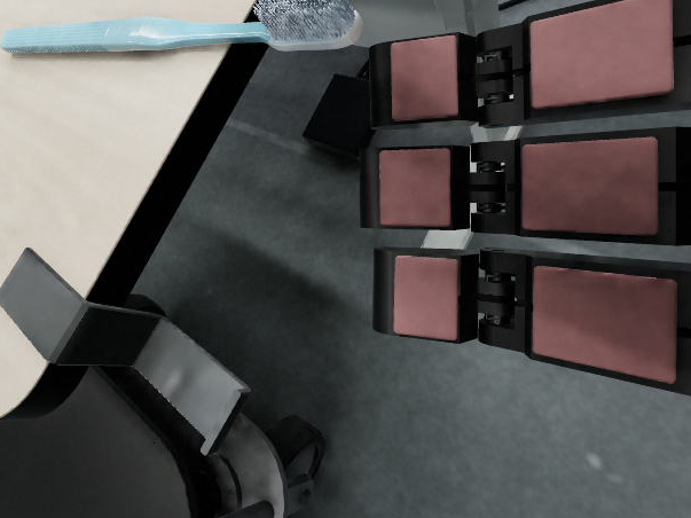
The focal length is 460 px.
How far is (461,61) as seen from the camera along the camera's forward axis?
5.36 inches

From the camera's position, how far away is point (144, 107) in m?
0.15

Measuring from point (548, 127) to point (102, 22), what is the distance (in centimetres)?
70.4

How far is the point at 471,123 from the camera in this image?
14.9 cm

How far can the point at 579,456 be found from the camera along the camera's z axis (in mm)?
639

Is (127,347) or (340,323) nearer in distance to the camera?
(127,347)

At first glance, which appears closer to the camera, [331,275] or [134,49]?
[134,49]

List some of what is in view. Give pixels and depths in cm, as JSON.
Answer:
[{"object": "light blue toothbrush", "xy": [331, 18], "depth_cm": 11.6}]

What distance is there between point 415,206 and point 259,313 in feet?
2.31

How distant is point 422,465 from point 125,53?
0.66 meters

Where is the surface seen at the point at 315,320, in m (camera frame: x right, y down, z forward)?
(-0.056, 0.095, 0.782)

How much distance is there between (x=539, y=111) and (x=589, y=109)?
0.01 meters

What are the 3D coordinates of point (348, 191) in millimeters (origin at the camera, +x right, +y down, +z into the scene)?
(0, -122, 814)

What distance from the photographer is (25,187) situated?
15.9cm

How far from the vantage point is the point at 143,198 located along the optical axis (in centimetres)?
13.8

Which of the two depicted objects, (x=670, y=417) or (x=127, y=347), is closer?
(x=127, y=347)

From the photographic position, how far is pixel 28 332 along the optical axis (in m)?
0.14

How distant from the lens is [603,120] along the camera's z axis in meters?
0.71
